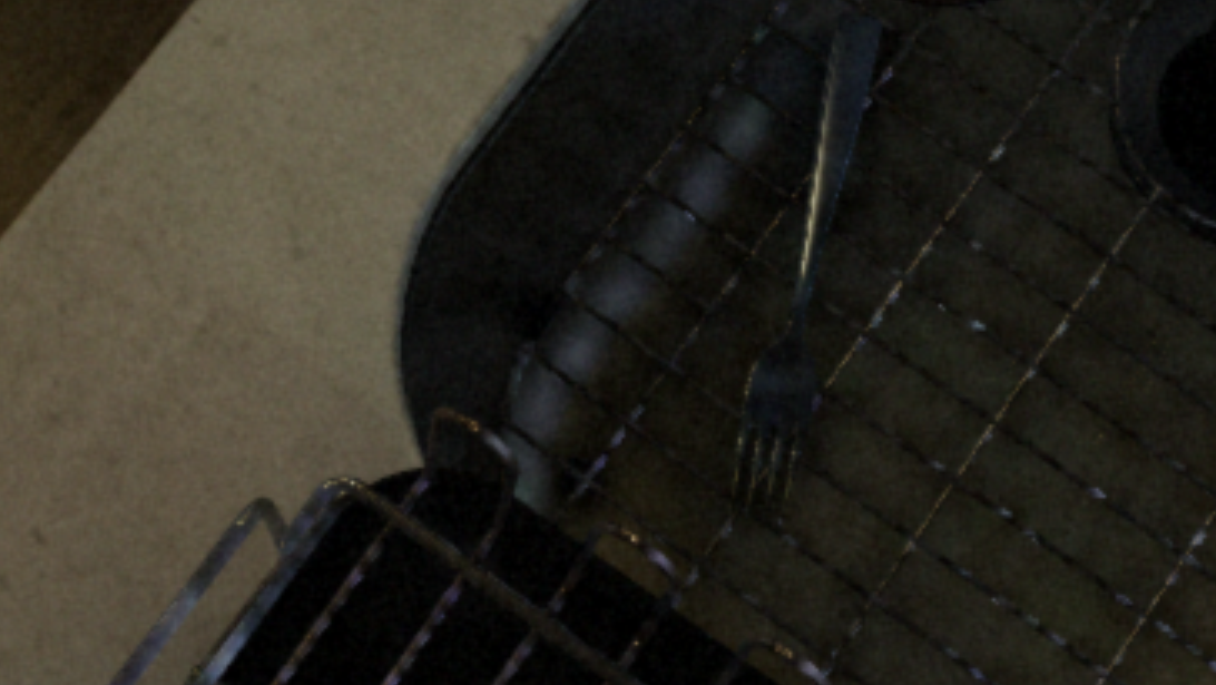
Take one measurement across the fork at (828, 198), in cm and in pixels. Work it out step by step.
True span ≈ 16.5 cm
Opposite edges: (773, 424), (872, 20)
Span in the image = √((872 − 773)² + (424 − 20)²) = 416 px
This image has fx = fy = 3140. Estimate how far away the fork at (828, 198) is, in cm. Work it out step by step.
Distance = focal length × true span ÷ span in the image = 3140 × 16.5 ÷ 416 = 124.5 cm
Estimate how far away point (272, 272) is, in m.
0.98
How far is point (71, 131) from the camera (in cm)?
194.3
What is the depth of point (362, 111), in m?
1.00
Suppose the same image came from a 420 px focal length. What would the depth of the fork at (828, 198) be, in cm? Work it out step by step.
Distance = focal length × true span ÷ span in the image = 420 × 16.5 ÷ 416 = 16.7 cm
